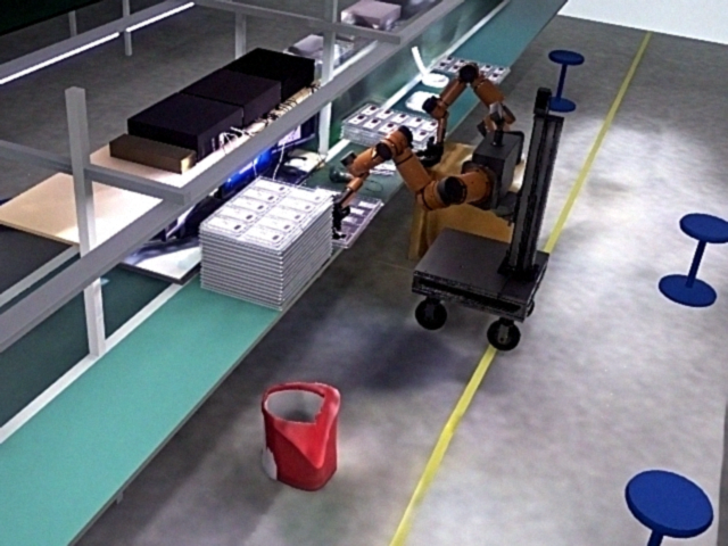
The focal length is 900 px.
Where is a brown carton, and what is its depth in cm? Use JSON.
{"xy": [155, 154], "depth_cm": 356.1}
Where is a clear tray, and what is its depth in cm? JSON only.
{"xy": [362, 220], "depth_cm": 428.8}
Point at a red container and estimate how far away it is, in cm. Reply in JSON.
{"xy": [288, 441], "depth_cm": 358.3}
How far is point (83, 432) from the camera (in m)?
2.889
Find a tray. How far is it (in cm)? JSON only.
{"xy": [304, 222], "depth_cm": 359.0}
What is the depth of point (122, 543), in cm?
345.1
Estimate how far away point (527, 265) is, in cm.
460.8
